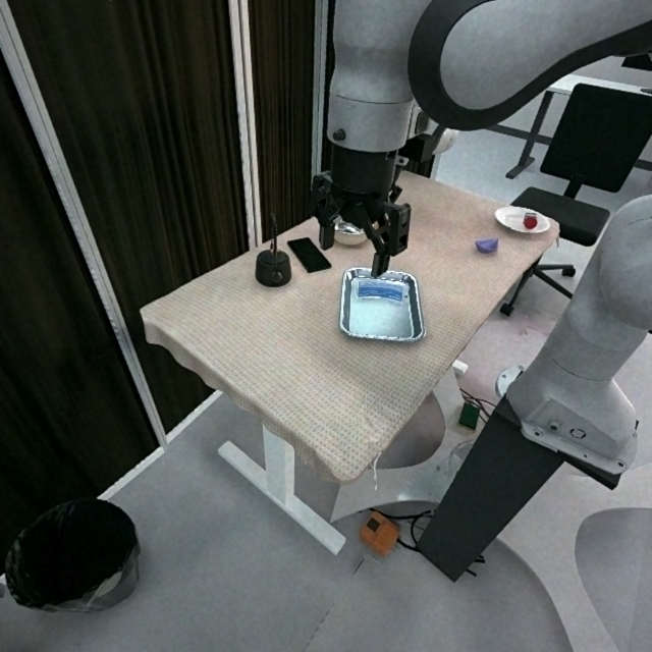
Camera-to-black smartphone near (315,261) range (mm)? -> 1077
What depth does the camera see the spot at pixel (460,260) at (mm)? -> 1143
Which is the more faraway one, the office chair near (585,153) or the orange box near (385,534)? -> office chair
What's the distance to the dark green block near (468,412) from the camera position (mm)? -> 1486
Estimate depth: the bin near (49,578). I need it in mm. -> 1031
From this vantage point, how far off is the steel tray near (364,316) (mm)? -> 930
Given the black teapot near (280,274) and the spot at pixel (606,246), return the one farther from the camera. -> black teapot near (280,274)
